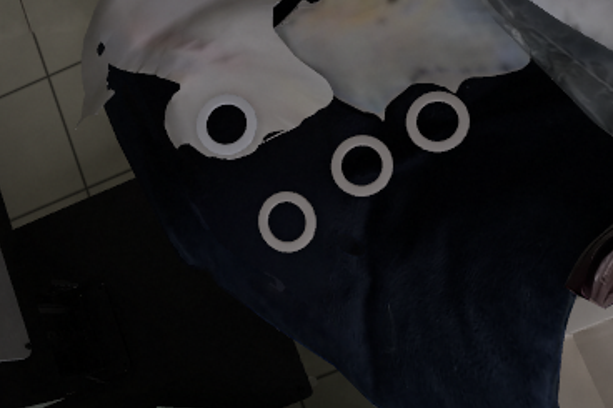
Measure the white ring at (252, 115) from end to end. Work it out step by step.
Actual size ≈ 5.6 cm
Opposite edges: (199, 138), (254, 110)
Size in the image = √((254 - 199)² + (138 - 110)²) = 62 px
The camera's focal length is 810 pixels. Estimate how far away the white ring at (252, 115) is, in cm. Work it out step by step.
Depth = focal length × actual size / size in the image = 810 × 5.6 / 62 = 73.2 cm
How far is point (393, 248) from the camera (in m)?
0.74
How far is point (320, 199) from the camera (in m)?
0.76
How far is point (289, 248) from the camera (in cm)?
76.4
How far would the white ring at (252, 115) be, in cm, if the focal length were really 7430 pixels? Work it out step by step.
Depth = focal length × actual size / size in the image = 7430 × 5.6 / 62 = 671.1 cm
